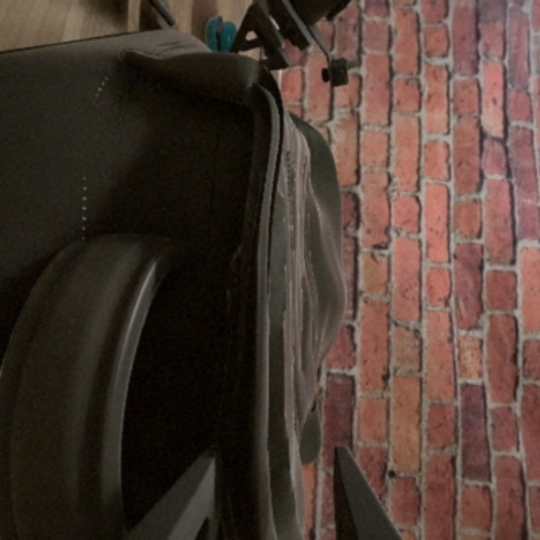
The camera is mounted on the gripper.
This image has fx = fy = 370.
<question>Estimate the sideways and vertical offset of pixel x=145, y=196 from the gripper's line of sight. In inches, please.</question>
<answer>Left 1.6 in; up 2.5 in.</answer>
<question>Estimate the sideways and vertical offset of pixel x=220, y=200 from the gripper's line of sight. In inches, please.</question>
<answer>Left 0.8 in; up 2.4 in.</answer>
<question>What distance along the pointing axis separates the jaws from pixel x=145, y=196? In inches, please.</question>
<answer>1.4 in.</answer>
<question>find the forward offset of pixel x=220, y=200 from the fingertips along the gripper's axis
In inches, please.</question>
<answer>1.7 in.</answer>
